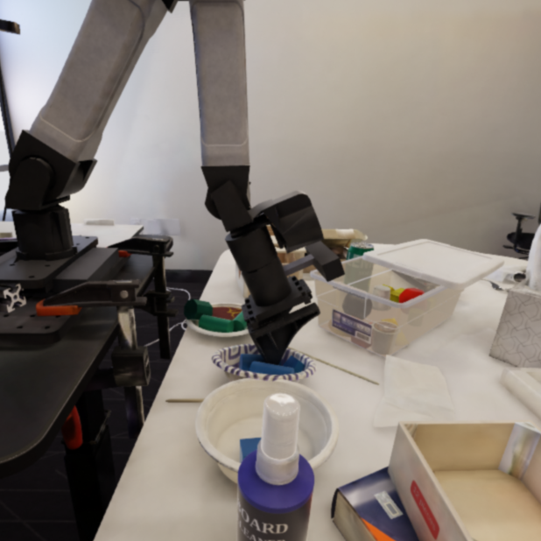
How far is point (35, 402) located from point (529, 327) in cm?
69.8

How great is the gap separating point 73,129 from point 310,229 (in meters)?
0.294

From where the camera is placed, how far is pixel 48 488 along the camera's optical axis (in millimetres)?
1194

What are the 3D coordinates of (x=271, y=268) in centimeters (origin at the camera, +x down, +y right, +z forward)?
(-0.2, 0.2, 49.9)

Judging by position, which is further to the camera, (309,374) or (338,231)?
(338,231)

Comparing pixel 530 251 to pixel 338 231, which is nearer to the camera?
pixel 530 251

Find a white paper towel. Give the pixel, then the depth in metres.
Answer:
(409,400), 0.524 metres

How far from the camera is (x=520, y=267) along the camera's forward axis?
1.087m

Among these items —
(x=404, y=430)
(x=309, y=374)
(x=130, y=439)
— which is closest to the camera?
(x=404, y=430)

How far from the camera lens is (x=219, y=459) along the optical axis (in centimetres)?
34.4

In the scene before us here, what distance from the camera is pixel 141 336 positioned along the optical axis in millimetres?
2172

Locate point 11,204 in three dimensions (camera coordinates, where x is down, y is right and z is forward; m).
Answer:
(-0.075, -0.297, 0.439)

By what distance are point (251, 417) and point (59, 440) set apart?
1287mm

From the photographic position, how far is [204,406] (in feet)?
1.358

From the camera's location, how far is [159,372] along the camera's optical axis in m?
1.843

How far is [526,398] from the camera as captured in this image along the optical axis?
54.1cm

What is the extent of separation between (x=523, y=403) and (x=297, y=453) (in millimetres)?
482

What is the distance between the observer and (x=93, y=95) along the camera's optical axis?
42.4cm
